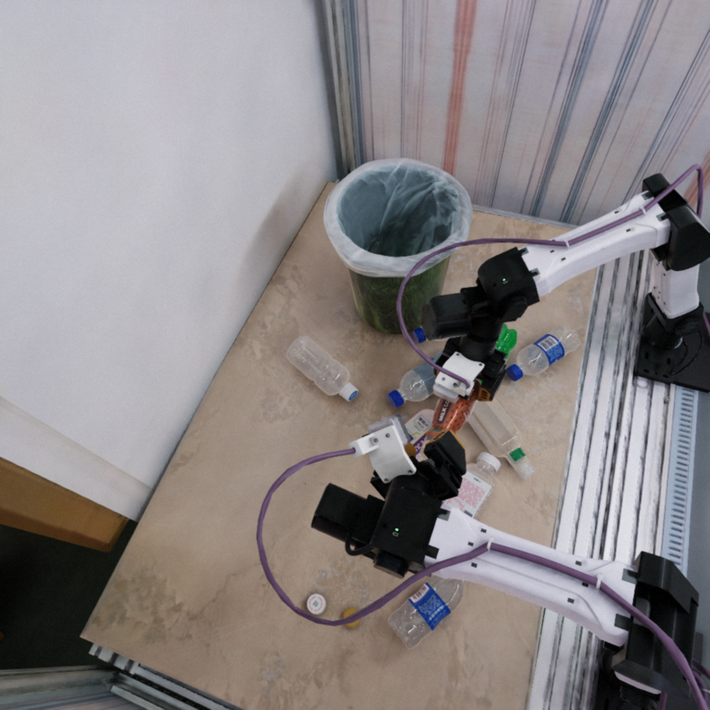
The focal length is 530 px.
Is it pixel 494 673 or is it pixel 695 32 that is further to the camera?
pixel 695 32

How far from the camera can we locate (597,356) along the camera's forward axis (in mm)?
1074

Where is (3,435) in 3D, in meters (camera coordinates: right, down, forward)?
(-0.434, 0.100, 0.650)

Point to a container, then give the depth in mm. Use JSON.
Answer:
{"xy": [396, 215], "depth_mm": 1060}

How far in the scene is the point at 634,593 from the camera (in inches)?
17.68

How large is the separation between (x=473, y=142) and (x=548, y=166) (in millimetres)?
175

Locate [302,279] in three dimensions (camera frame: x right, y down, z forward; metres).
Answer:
(-0.120, -0.172, 1.204)

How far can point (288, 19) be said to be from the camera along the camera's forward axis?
3.164 feet

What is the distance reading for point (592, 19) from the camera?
911 mm

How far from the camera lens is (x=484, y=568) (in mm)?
490

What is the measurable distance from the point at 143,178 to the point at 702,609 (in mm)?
1071

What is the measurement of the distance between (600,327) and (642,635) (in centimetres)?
79.0

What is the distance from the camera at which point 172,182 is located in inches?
31.61

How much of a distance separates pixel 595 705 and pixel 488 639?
16.5 centimetres

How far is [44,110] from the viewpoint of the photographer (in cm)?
57.4

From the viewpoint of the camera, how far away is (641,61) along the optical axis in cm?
93.8

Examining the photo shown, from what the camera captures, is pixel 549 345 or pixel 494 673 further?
pixel 549 345

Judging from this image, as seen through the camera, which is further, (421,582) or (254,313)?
(254,313)

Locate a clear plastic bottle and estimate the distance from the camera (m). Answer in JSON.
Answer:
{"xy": [410, 620], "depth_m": 0.804}
